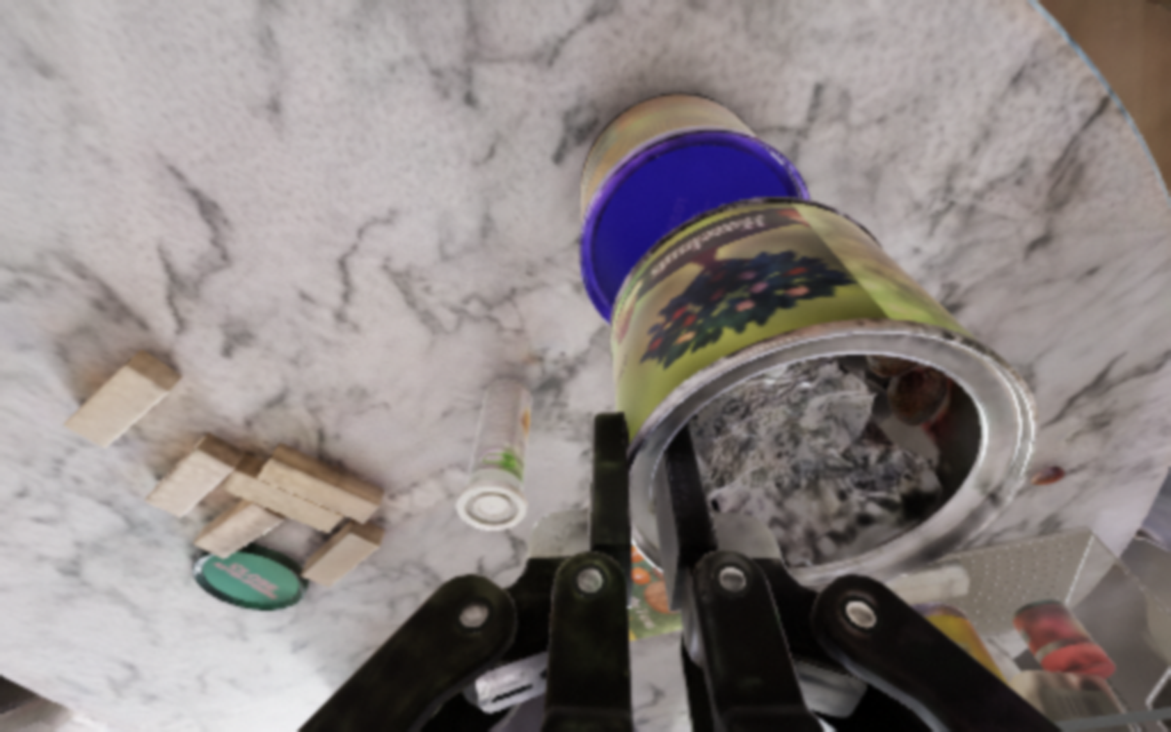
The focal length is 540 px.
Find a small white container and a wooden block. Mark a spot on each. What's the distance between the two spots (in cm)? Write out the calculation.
Small white container: at (508, 438), depth ≈ 28.5 cm
Wooden block: at (312, 472), depth ≈ 35.3 cm
Difference across the image ≈ 14.2 cm
Depth difference = 35.3 - 28.5 = 6.8 cm
Straight-line distance = √(difference across the image² + depth difference²) = √(14.2² + 6.8²) = 15.7 cm
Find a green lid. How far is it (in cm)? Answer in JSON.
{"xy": [275, 582], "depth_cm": 44.1}
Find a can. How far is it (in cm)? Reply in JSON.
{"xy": [648, 110], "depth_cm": 21.7}
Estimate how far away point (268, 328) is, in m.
0.301
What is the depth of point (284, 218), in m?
0.264
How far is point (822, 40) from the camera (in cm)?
22.2
